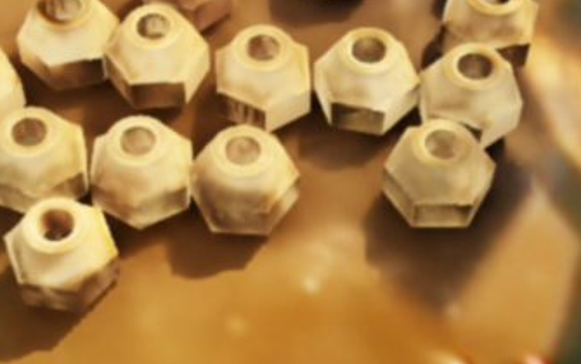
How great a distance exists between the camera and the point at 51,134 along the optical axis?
273 millimetres

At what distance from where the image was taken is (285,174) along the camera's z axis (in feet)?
0.898

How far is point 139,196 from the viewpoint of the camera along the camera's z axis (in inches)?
10.68

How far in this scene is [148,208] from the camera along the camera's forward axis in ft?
0.898

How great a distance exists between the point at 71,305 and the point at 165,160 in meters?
0.035

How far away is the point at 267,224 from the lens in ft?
0.900

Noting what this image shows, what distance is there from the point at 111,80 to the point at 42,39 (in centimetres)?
1.9

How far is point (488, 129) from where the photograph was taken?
11.24 inches

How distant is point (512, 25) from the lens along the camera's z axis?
11.65 inches

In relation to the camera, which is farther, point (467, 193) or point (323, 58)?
point (323, 58)

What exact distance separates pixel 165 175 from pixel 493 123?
0.071 metres

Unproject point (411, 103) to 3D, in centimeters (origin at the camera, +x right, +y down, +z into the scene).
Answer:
(2.7, -1.7, 29.6)

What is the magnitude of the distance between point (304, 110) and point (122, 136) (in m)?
0.044

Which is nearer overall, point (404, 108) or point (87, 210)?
point (87, 210)

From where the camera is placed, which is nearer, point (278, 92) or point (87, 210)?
point (87, 210)

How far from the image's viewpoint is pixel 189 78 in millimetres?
294

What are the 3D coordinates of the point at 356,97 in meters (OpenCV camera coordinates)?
(0.014, -0.018, 0.286)
